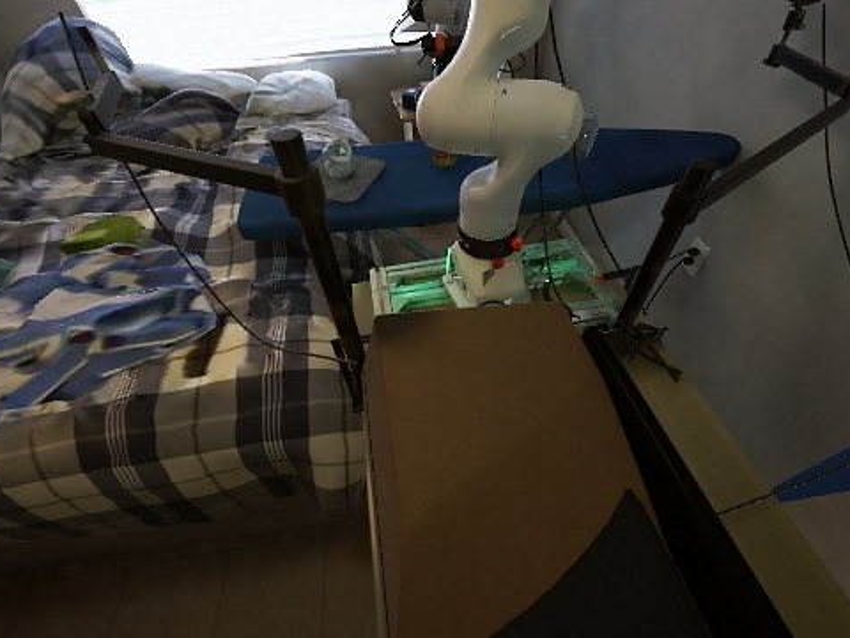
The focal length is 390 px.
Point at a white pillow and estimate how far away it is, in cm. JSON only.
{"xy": [309, 87], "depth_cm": 175.9}
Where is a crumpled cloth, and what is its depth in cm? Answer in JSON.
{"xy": [339, 156], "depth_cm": 103.3}
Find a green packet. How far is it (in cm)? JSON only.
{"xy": [126, 225], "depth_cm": 113.7}
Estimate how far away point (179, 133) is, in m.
1.553
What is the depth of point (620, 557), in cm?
41.1
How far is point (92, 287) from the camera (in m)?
1.021
